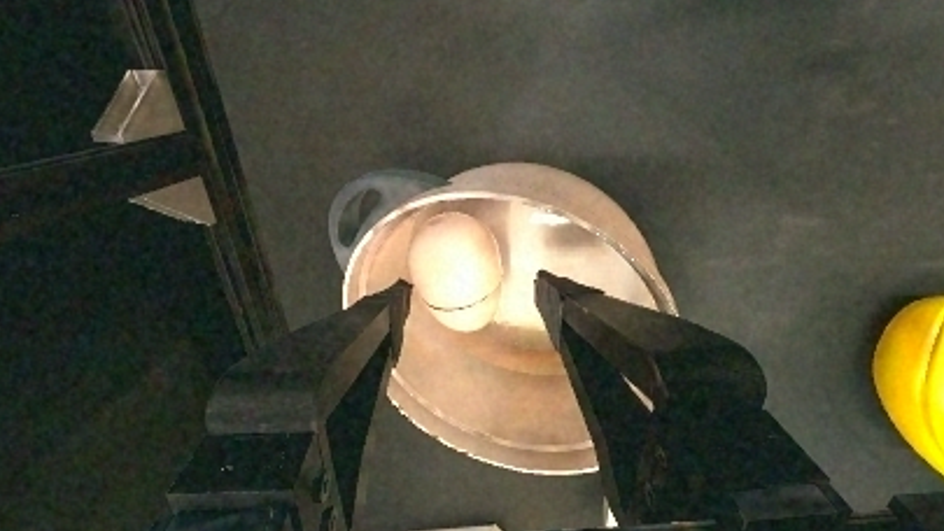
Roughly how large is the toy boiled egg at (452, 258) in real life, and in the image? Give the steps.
Physical size ≈ 3.8 cm
Edge pixels: (432, 217), (475, 302)
Size in pixels = √((475 − 432)² + (302 − 217)²) = 95 px
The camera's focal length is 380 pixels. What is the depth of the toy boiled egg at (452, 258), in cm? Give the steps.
Distance = focal length × physical size / size in pixels = 380 × 3.8 / 95 = 15.2 cm
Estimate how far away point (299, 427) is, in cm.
6.8
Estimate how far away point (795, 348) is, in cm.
15.2
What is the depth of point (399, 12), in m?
0.15
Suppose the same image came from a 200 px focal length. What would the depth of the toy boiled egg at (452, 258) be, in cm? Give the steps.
Distance = focal length × physical size / size in pixels = 200 × 3.8 / 95 = 8.0 cm
